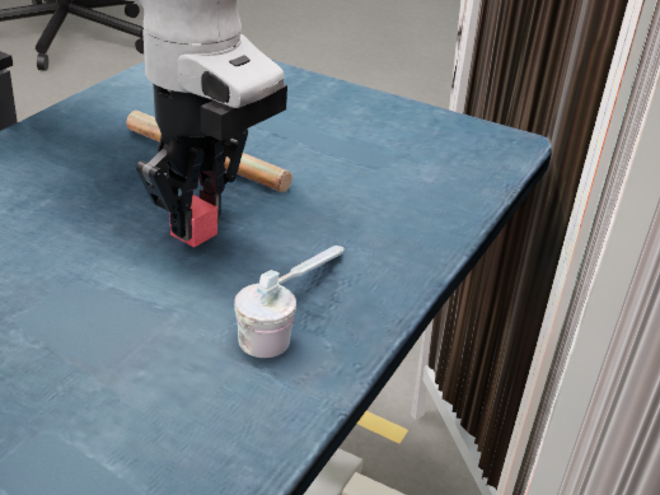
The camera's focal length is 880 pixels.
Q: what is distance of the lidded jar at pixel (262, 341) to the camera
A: about 76.3 cm
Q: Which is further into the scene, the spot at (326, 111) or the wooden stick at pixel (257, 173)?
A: the spot at (326, 111)
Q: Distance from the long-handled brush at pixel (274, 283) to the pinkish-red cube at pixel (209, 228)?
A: about 17.9 cm
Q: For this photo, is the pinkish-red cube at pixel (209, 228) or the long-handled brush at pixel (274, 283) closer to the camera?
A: the long-handled brush
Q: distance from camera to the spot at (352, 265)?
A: about 90.4 cm
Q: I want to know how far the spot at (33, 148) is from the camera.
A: about 105.9 cm
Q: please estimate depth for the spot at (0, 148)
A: about 105.4 cm
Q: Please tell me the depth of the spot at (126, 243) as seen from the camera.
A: about 90.8 cm
